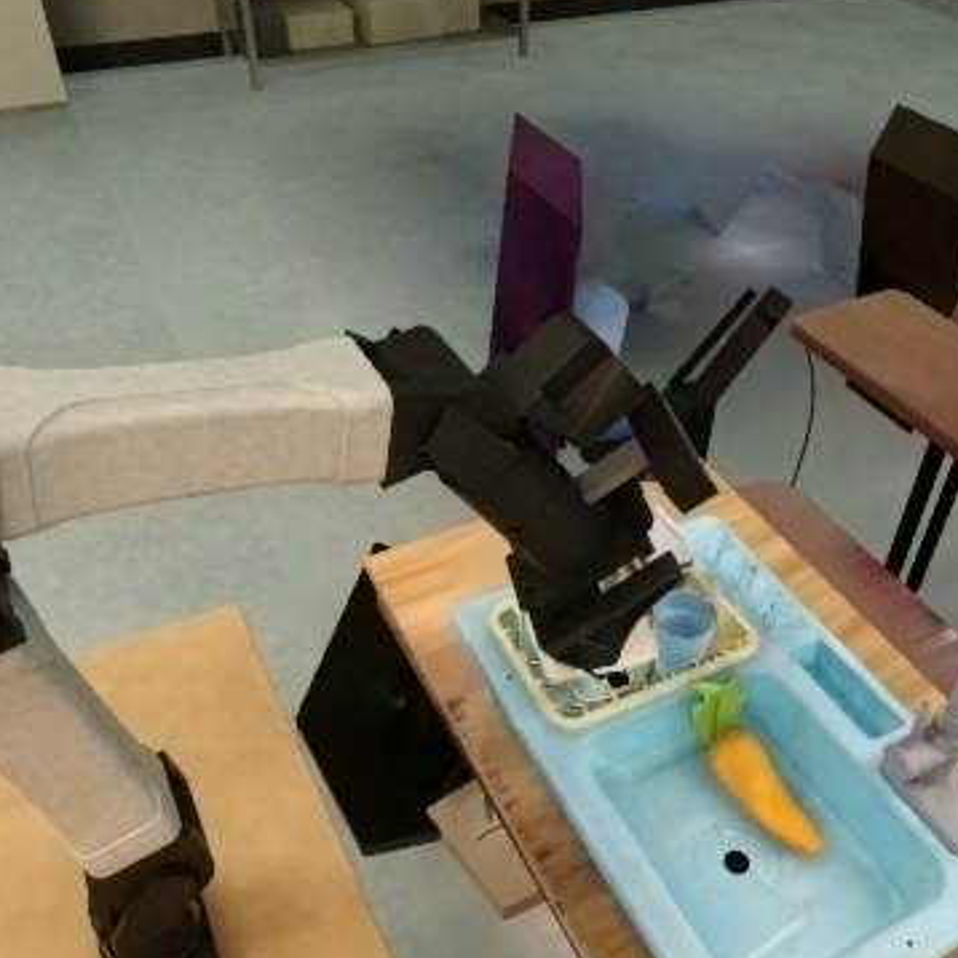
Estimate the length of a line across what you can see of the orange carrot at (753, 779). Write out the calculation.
Actual size ~ 12.2 cm
Opposite edges: (705, 682), (784, 842)
Size in pixels = sqrt((784 - 705)**2 + (842 - 682)**2) = 178 px
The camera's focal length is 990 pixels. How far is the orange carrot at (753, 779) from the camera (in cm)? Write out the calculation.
Distance from the camera = focal length * actual size / size in pixels = 990 * 12.2 / 178 = 67.9 cm
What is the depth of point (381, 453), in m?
0.487
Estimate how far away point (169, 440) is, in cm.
43.5
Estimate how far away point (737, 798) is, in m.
0.719
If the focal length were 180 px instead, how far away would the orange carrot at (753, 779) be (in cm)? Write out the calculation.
Distance from the camera = focal length * actual size / size in pixels = 180 * 12.2 / 178 = 12.3 cm
